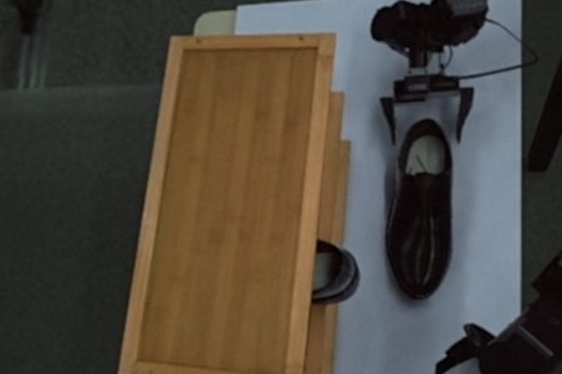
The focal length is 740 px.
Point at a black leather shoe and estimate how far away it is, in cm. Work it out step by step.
Pixel: (417, 240)
Edge pixels: (418, 300), (420, 119)
Size in pixels = √((420 - 418)² + (300 - 119)²) = 181 px
Real size ≈ 29.7 cm
Distance = focal length · real size / size in pixels = 740 · 29.7 / 181 = 121.4 cm
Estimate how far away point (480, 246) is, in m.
1.188
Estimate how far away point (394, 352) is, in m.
1.183
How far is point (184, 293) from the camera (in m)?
0.911
